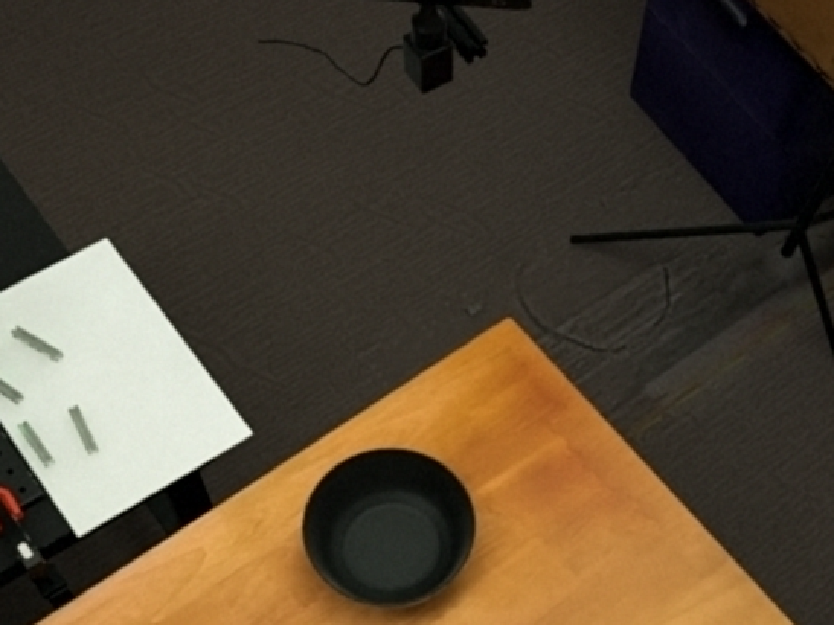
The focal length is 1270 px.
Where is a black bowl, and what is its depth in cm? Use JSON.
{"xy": [400, 549], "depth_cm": 129.6}
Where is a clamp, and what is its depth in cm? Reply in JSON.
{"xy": [3, 503], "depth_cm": 123.9}
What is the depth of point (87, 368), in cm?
134.1
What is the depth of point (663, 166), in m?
2.478
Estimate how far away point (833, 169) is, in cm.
201.9
